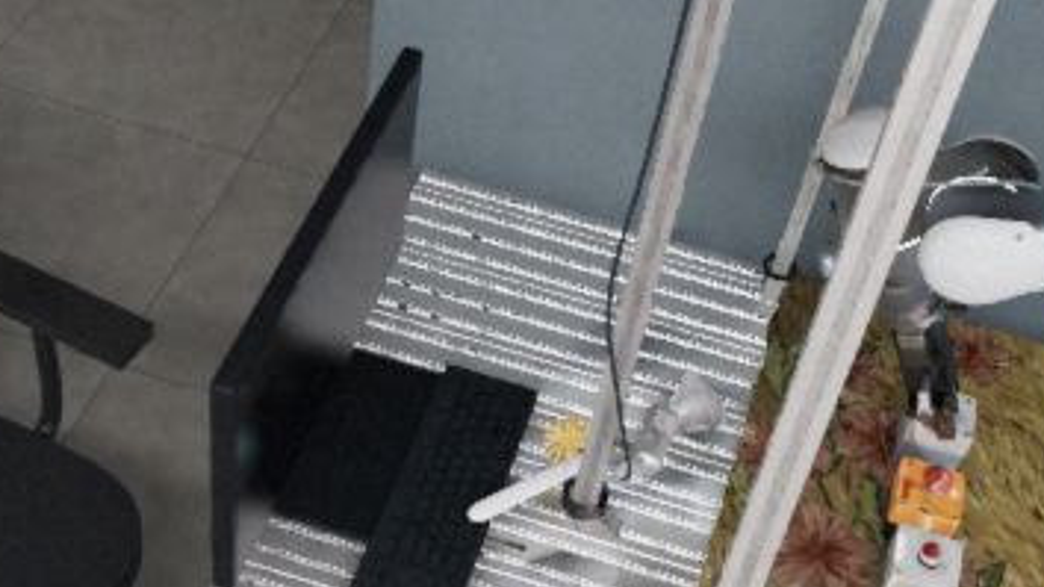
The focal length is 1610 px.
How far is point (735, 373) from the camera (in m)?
2.036
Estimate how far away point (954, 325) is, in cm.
215.3
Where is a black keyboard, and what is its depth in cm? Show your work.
Position in the image: (426, 526)
Opposite edges: (380, 518), (477, 554)
Span in pixels = √((477 − 380)² + (554 − 518)²) = 103 px
Physical span ≈ 11.5 cm
Distance from the camera = focal length × physical span / span in pixels = 1610 × 11.5 / 103 = 179.8 cm
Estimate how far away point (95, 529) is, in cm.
204.7
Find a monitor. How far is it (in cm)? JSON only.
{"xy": [352, 423], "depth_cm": 187.6}
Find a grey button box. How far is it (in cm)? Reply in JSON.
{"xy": [921, 576], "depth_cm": 175.2}
